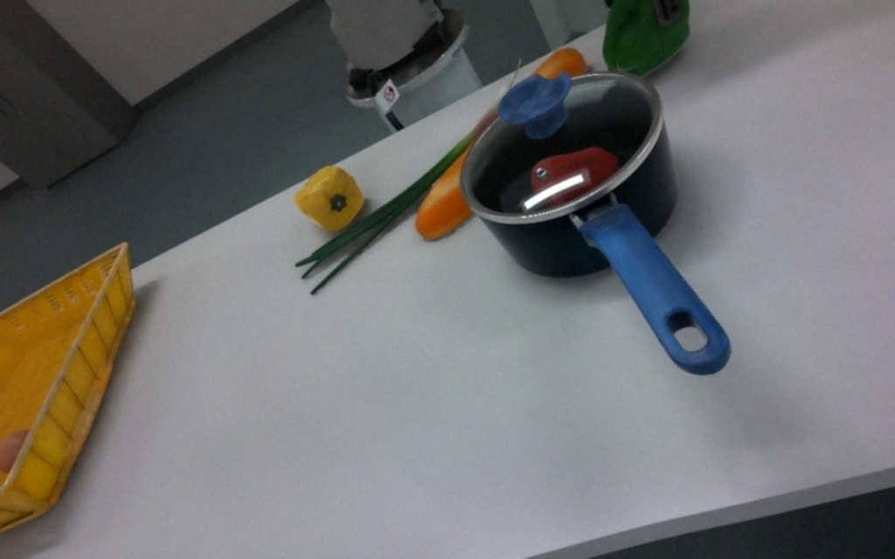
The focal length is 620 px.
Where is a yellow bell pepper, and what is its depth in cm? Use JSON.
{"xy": [335, 204], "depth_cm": 72.5}
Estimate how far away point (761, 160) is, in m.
0.498
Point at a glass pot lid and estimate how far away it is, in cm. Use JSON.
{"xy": [592, 114], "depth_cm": 47.6}
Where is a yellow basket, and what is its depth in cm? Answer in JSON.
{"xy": [102, 320], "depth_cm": 81.8}
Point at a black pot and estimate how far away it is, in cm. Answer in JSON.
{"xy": [627, 247], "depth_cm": 37.6}
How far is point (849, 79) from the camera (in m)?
0.506
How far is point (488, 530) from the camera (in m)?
0.412
